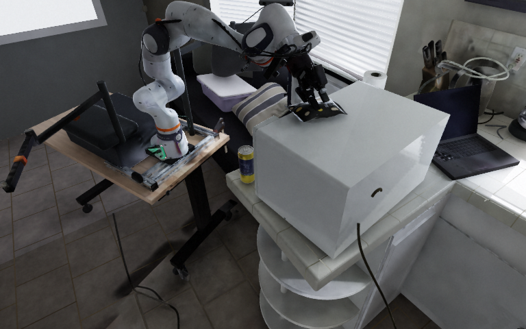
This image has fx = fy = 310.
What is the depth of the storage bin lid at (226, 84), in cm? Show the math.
Physical size ≈ 41.7 cm
Edges: (204, 84), (252, 86)
Size in pixels = √((252 - 204)² + (86 - 84)²) = 48 px
Depth = focal length · physical size / size in pixels = 310 · 41.7 / 48 = 269.3 cm
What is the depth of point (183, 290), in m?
1.87
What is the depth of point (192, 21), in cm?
102.1
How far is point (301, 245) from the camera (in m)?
1.00
